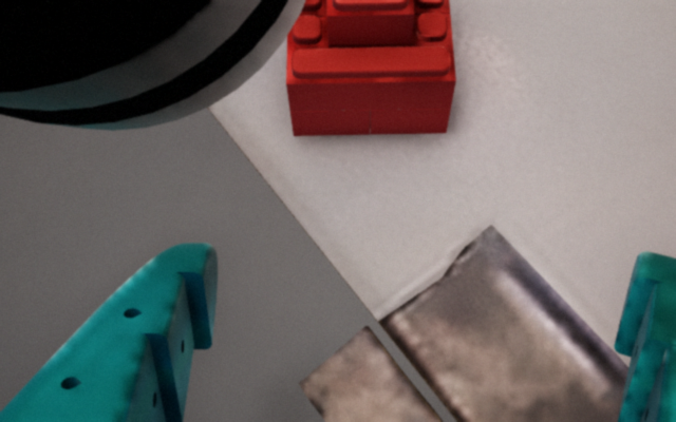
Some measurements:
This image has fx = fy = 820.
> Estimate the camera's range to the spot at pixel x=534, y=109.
6.8 in
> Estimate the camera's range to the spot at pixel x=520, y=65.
7.0 in
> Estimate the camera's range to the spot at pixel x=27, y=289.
6.0 in
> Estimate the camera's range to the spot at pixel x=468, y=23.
7.2 in
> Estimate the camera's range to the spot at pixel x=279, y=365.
5.8 in
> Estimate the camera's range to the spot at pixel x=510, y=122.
6.7 in
